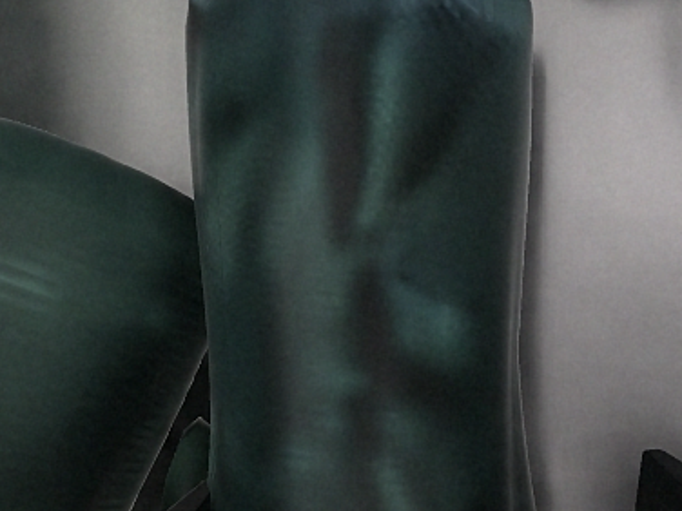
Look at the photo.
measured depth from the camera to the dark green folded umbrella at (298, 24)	0.100 meters.
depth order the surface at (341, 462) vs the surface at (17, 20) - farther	The surface at (17, 20).
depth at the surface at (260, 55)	0.102 meters.
